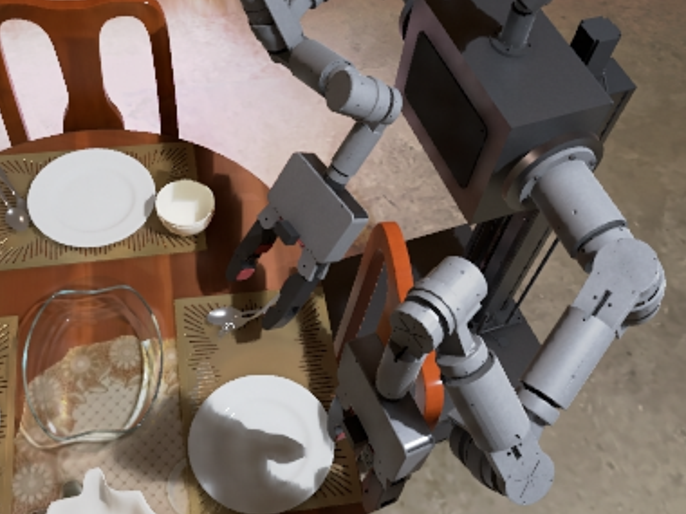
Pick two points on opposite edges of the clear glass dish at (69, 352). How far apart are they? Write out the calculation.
Real size ~ 24.5 cm
Opposite edges: (21, 364), (162, 364)
Apparent size = 162 - 21 = 141 px
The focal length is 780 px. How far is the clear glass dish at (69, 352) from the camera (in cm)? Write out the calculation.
Depth = focal length * real size / apparent size = 780 * 24.5 / 141 = 135.5 cm
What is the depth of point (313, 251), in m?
1.344
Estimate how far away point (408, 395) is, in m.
1.017
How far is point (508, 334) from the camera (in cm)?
205.0
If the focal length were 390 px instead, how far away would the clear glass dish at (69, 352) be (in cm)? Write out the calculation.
Depth = focal length * real size / apparent size = 390 * 24.5 / 141 = 67.8 cm
